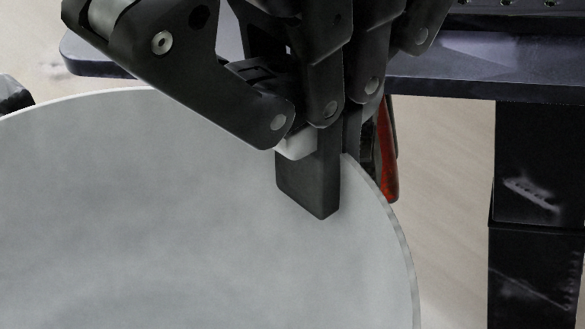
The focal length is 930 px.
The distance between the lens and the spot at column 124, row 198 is thirty-one centimetres.
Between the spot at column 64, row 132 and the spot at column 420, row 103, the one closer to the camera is the spot at column 64, row 132.
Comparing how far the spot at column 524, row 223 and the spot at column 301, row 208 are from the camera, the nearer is the spot at column 301, row 208.
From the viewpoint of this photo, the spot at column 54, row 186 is thirty centimetres away.
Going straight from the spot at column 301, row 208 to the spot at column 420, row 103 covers one hundred thirty-nine centimetres.
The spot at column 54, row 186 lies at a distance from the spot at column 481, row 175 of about one hundred twenty-seven centimetres.
